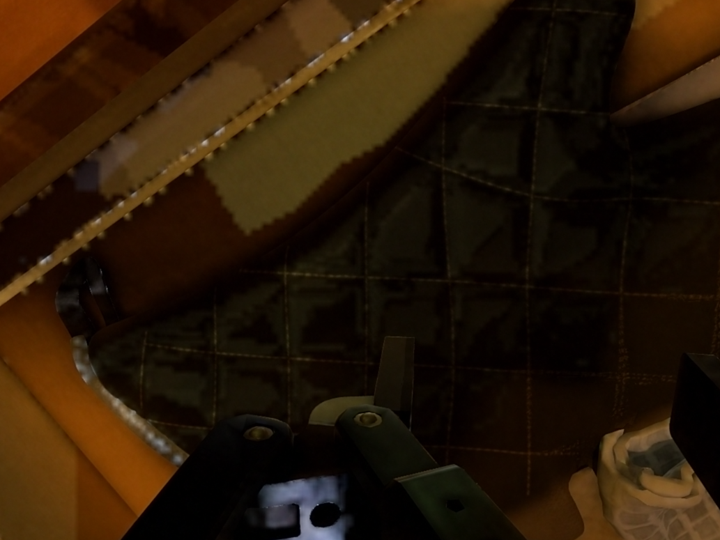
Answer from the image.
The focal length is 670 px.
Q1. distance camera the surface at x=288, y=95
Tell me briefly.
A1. Approximately 27.9 cm.

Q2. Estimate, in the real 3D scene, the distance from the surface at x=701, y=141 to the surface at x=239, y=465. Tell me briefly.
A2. ~20.8 cm

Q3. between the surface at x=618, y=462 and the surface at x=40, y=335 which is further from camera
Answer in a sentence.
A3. The surface at x=40, y=335 is further.

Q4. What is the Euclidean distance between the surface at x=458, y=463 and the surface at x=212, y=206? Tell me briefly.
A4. Roughly 15.2 cm in a straight line.

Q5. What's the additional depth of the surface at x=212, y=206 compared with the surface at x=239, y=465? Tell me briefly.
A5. 19.5 cm behind.

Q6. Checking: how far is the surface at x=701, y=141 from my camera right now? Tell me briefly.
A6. Around 23.7 cm.

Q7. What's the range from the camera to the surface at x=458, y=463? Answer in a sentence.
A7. Its depth is about 27.2 cm.

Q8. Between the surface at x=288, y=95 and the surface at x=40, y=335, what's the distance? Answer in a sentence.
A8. The distance is about 17.1 cm.

